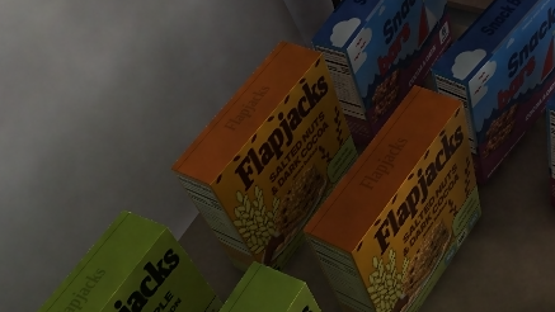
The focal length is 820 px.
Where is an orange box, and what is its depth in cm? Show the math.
Pixel: (434, 193)
Edges: (339, 302), (464, 112)
Apparent span = sqrt((464 - 339)^2 + (302 - 112)^2) = 227 px
Physical span: about 17.6 cm
Distance = focal length * physical span / apparent span = 820 * 17.6 / 227 = 63.6 cm
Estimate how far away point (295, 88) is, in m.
0.662
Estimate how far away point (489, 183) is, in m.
0.756
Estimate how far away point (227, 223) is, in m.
0.665
